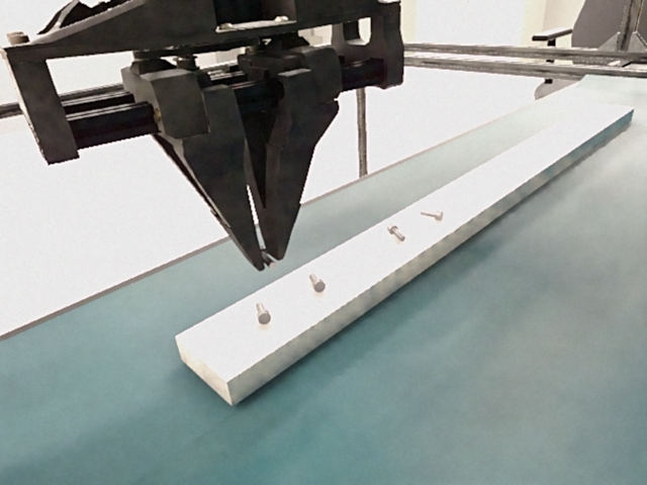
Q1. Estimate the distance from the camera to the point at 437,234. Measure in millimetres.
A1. 301 mm

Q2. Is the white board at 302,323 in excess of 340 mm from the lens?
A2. No

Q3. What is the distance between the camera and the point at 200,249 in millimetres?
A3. 340 mm

